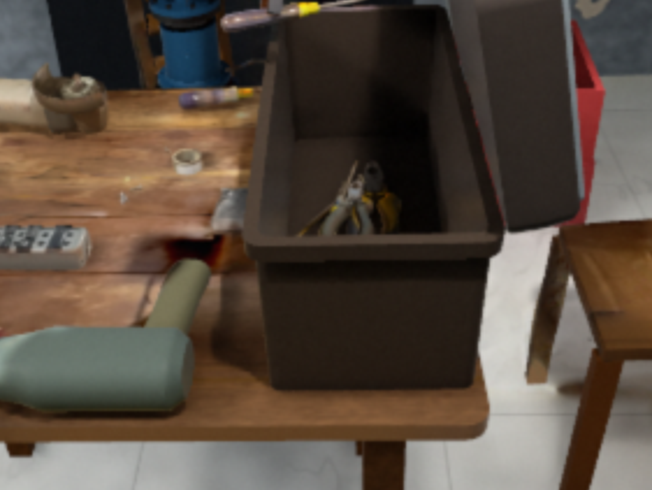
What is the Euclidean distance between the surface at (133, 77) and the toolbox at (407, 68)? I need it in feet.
6.1

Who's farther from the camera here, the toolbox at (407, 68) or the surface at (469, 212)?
toolbox at (407, 68)

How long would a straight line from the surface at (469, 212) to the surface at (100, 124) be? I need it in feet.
2.1

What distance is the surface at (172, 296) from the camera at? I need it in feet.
3.0

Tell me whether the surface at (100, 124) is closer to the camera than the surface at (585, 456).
Yes

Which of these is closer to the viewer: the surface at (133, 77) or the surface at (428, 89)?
surface at (428, 89)

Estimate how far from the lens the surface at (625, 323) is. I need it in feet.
4.6

